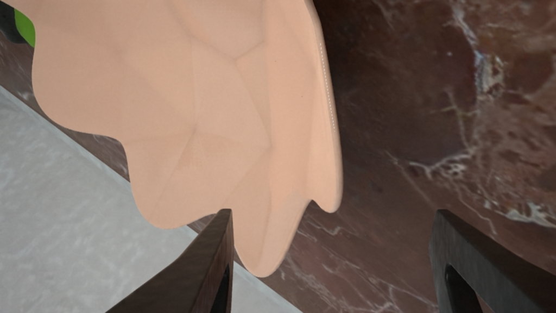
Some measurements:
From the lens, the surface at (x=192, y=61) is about 29.8 centimeters away.
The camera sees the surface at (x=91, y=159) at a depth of 60.7 centimeters.
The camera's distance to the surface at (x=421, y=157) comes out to 23.8 centimeters.
